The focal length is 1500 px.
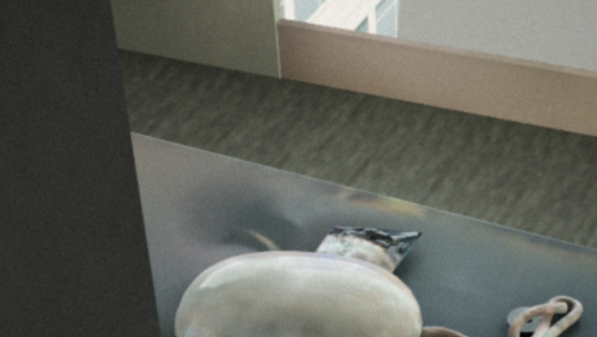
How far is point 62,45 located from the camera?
21.4 centimetres

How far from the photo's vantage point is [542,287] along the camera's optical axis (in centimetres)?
55.0

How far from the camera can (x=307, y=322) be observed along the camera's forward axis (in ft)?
1.65

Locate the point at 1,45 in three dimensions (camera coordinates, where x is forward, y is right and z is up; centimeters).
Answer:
(20.2, -4.0, 1.7)

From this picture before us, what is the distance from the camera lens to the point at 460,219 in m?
0.59

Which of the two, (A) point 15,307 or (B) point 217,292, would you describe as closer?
(A) point 15,307

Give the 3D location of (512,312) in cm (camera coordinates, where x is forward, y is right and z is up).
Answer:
(53.6, 7.7, -5.2)

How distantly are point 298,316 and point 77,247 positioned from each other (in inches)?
11.01

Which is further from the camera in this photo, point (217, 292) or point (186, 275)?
point (186, 275)

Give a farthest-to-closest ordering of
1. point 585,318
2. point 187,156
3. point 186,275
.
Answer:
point 187,156 → point 186,275 → point 585,318

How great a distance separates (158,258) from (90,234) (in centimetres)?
35.1

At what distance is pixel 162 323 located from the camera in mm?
548

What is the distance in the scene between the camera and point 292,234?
58.8cm

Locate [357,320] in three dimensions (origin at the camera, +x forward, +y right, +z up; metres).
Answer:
(0.503, 0.020, -0.051)

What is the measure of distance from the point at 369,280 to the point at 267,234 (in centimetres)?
8.3

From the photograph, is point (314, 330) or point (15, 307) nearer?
point (15, 307)

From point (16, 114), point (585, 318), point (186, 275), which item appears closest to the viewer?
point (16, 114)

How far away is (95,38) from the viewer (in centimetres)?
22.1

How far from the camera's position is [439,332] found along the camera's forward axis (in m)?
0.53

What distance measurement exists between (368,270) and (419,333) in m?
0.03

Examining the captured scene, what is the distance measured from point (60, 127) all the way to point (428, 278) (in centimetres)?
35.4

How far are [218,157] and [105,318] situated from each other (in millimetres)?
398

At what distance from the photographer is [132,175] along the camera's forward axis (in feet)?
0.78
